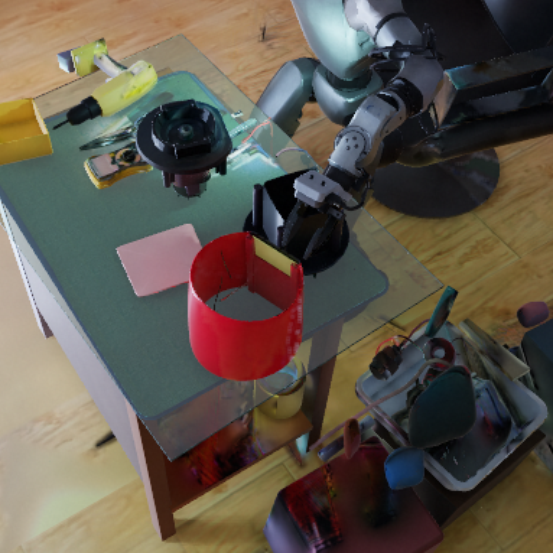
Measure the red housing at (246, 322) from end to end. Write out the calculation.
Actual span ≈ 24.4 cm
Opposite edges: (246, 232), (246, 381)
Apparent span = 381 − 232 = 149 px
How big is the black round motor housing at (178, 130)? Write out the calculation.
Actual span ≈ 15.3 cm
Opposite edges: (159, 106), (210, 172)
Apparent span = √((210 − 159)² + (172 − 106)²) = 83 px
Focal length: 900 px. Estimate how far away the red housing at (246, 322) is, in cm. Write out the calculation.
Depth = focal length × actual span / apparent span = 900 × 24.4 / 149 = 147.4 cm
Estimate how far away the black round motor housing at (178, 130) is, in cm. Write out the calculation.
Depth = focal length × actual span / apparent span = 900 × 15.3 / 83 = 165.9 cm
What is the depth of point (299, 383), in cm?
195.0
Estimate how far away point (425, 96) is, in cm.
135.7
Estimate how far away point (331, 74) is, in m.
1.820
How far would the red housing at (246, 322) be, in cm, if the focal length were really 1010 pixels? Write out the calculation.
Depth = focal length × actual span / apparent span = 1010 × 24.4 / 149 = 165.4 cm
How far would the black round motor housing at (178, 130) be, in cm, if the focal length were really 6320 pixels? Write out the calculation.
Depth = focal length × actual span / apparent span = 6320 × 15.3 / 83 = 1165.0 cm
